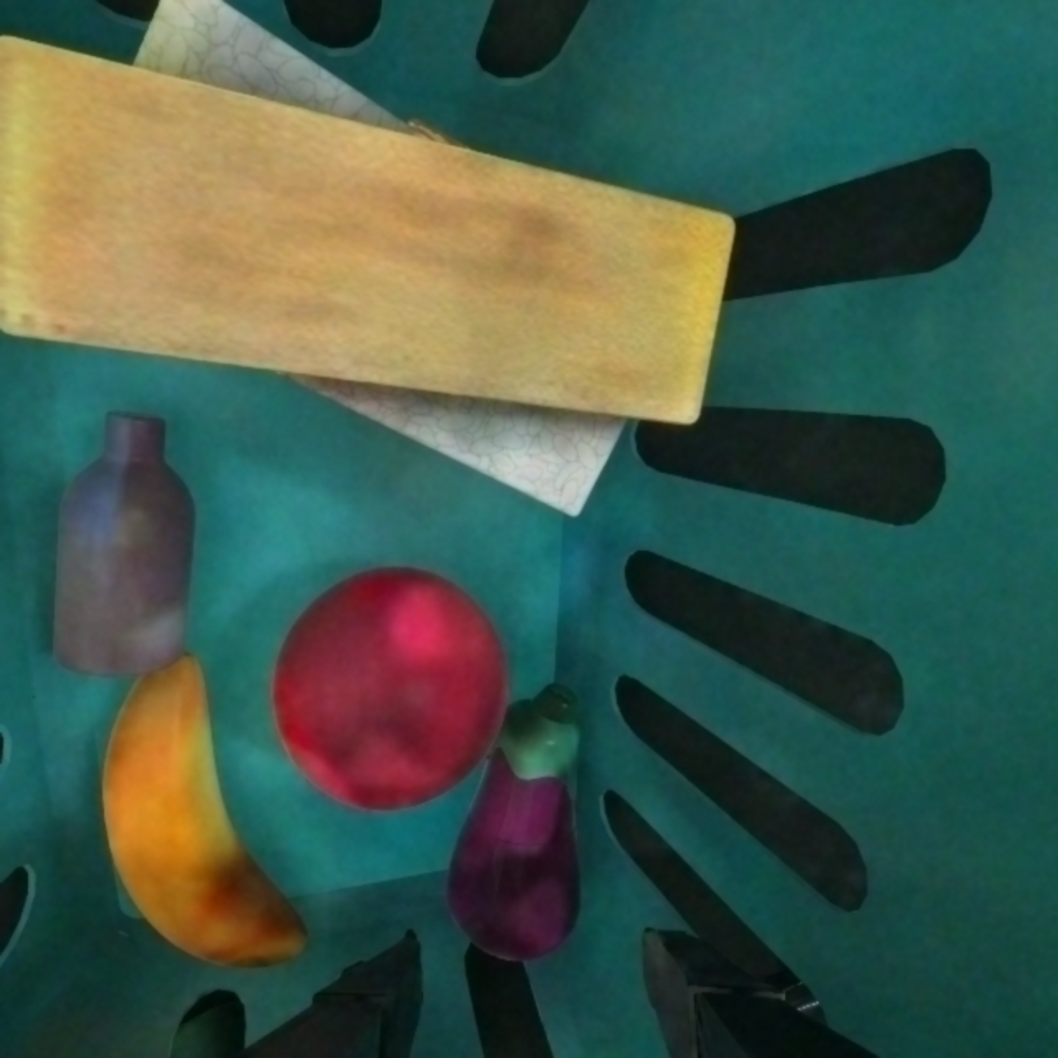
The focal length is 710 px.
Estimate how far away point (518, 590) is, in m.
0.167
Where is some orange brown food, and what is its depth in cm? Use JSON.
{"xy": [184, 815], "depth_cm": 13.5}
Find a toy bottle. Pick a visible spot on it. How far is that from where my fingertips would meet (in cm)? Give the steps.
Where the fingertips would meet: pixel (533, 940), depth ~ 13.3 cm
Toy bottle: pixel (118, 524), depth ~ 11.8 cm
Ahead = object depth - fingertip depth = 11.8 - 13.3 = -1.5 cm
Right of the fingertips ~ -6.9 cm
Down from the fingertips ~ -7.7 cm
Distance = sqrt(ahead**2 + right**2 + down**2) = sqrt((-1.5)**2 + (-6.9)**2 + (-7.7)**2) = 10.4 cm
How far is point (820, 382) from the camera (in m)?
0.110
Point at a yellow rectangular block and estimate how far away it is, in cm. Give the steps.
Location: (129, 225)
Edges: (321, 376), (369, 125)
Apparent span = sqrt((369 - 321)**2 + (376 - 125)**2) = 256 px
True span ~ 2.5 cm
Depth = focal length * true span / apparent span = 710 * 2.5 / 256 = 6.9 cm
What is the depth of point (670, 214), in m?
0.082
